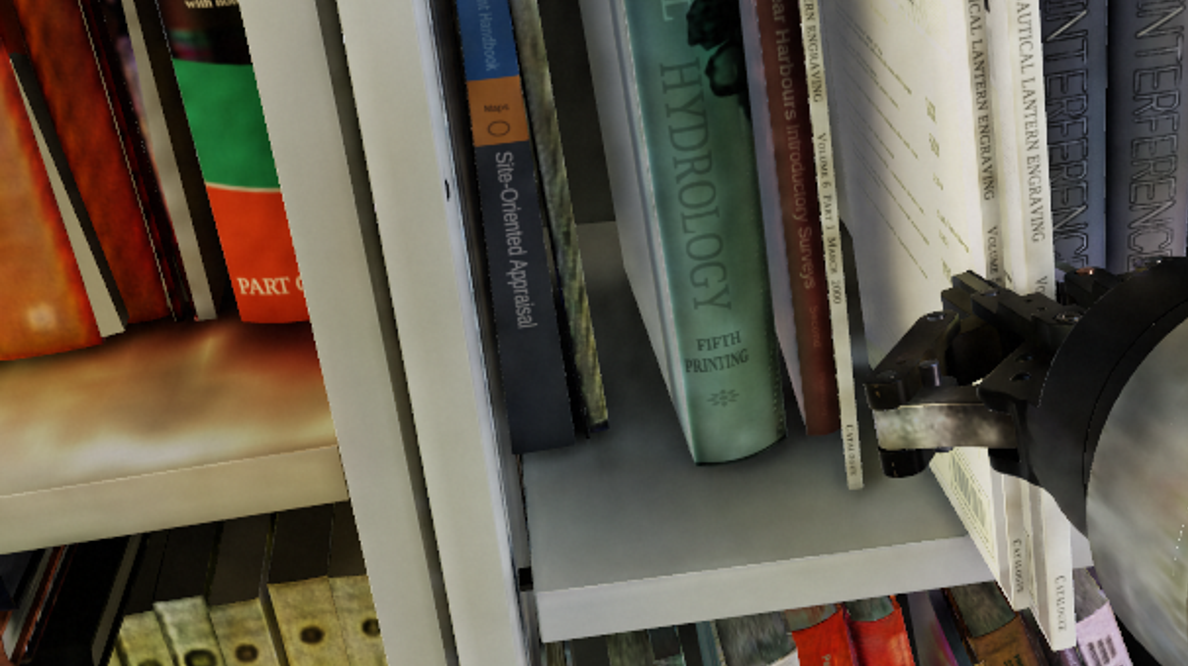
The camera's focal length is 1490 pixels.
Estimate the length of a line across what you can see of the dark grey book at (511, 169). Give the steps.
True span ≈ 2.0 cm
Opposite edges: (477, 174), (533, 166)
Apparent span = √((533 − 477)² + (174 − 166)²) = 57 px
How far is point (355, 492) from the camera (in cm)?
46.2
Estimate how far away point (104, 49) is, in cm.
52.5
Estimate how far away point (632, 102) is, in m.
0.541
